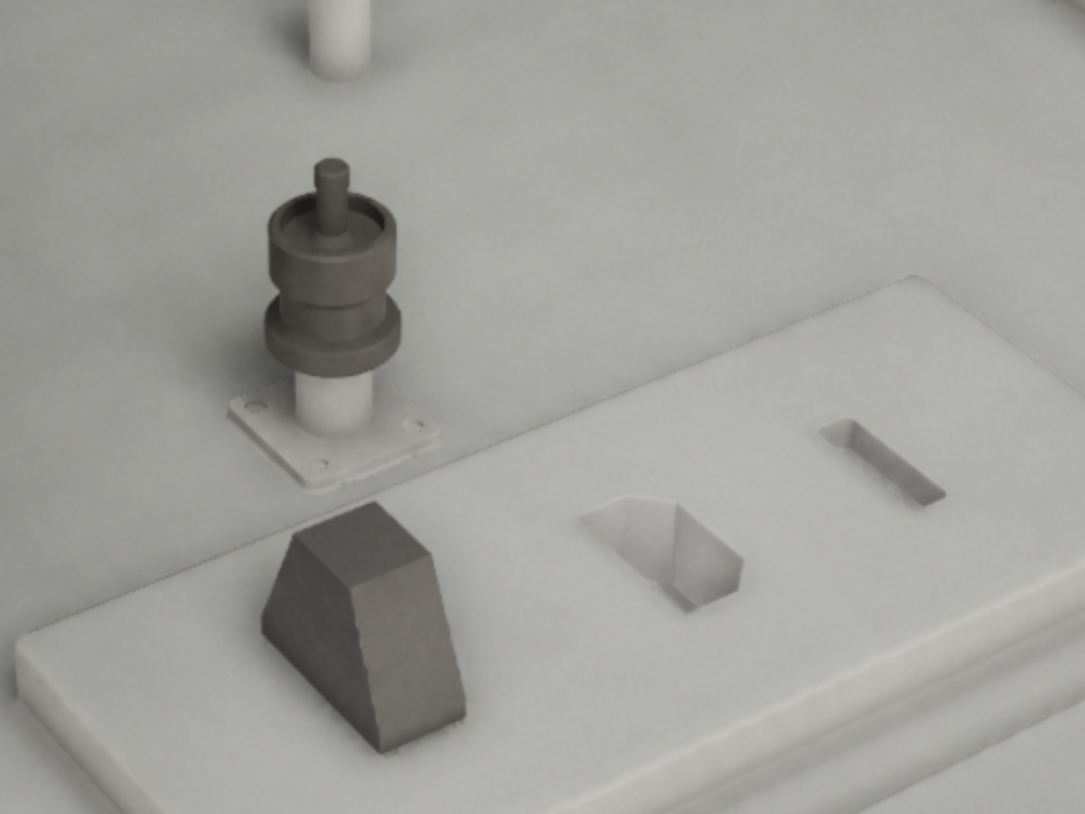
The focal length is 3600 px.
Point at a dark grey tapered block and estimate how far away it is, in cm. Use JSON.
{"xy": [379, 619], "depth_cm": 33.5}
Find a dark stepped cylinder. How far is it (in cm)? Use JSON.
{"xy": [354, 251], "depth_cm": 37.4}
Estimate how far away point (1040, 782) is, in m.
0.340
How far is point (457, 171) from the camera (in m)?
0.437
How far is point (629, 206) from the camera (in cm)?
43.2
